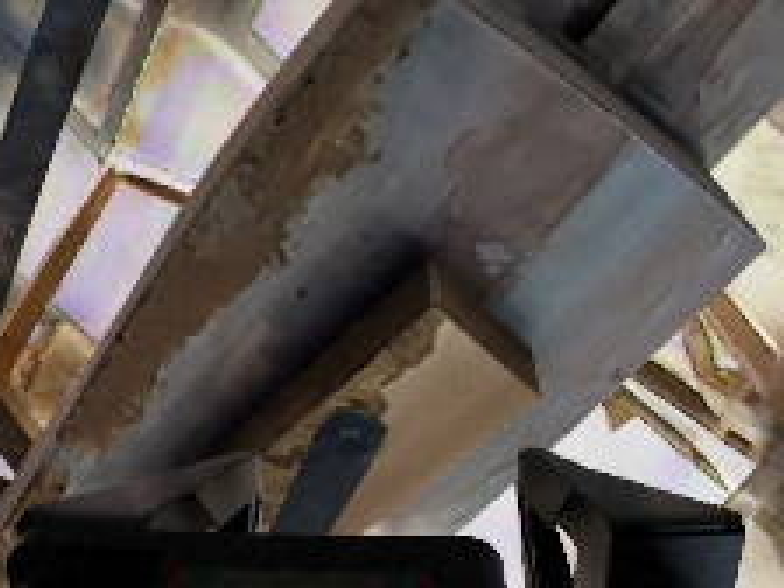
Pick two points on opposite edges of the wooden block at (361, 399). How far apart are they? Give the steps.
Actual size ≈ 6.4 cm
Opposite edges: (322, 355), (433, 480)
Size in pixels = √((433 - 322)² + (480 - 355)²) = 167 px
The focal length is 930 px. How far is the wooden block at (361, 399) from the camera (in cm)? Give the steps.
Distance = focal length · actual size / size in pixels = 930 · 6.4 / 167 = 35.6 cm
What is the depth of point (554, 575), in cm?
18.4
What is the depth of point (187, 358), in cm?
35.6
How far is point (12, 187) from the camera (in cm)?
45.8
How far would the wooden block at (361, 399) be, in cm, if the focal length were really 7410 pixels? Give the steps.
Distance = focal length · actual size / size in pixels = 7410 · 6.4 / 167 = 284.0 cm
